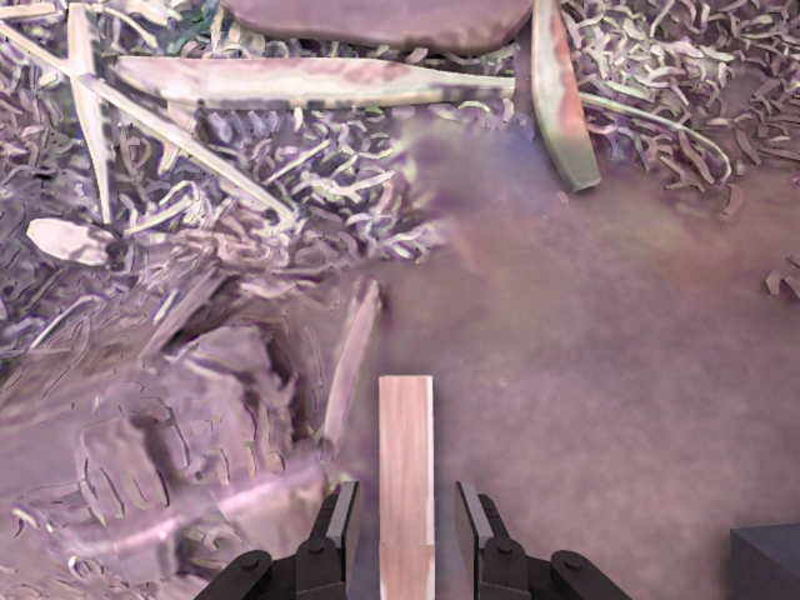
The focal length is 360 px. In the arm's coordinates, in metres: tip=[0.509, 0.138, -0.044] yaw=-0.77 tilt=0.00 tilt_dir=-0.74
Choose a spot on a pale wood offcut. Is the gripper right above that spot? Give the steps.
Pale wood offcut: pixel (349, 74)
Going straight down, the gripper lands at: (407, 492)
Gap right in the picture ≈ -0.035 m
Gap up in the picture ≈ 0.230 m
Picture right, in the arm's axes = (cos(yaw), sin(yaw)) = (cos(-0.77), sin(-0.77)) = (0.718, -0.696)
Picture up, in the arm's axes = (-sin(yaw), cos(yaw)) = (0.696, 0.718)
Move = gap right * picture right + gap up * picture up = -0.035 * (0.718, -0.696) + 0.230 * (0.696, 0.718) = (0.135, 0.190) m
Target = tip + move = (0.509, 0.138) + (0.135, 0.190) = (0.644, 0.328) m
Distance to move = sqrt(0.135^2 + 0.190^2) = 0.233 m
Lined up (within 0.02 m)? 0.233 >= 0.02, so no
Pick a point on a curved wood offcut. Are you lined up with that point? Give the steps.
Curved wood offcut: pixel (554, 108)
Going straight down, the gripper lands at: (407, 492)
Gap right in the picture ≈ 0.087 m
Gap up in the picture ≈ 0.197 m
Picture right, in the arm's axes = (cos(yaw), sin(yaw)) = (cos(-0.77), sin(-0.77)) = (0.718, -0.696)
Picture up, in the arm's axes = (-sin(yaw), cos(yaw)) = (0.696, 0.718)
Move = gap right * picture right + gap up * picture up = 0.087 * (0.718, -0.696) + 0.197 * (0.696, 0.718) = (0.200, 0.081) m
Target = tip + move = (0.509, 0.138) + (0.200, 0.081) = (0.709, 0.219) m
Distance to move = sqrt(0.200^2 + 0.081^2) = 0.216 m
Lined up (within 0.02 m)? 0.216 >= 0.02, so no
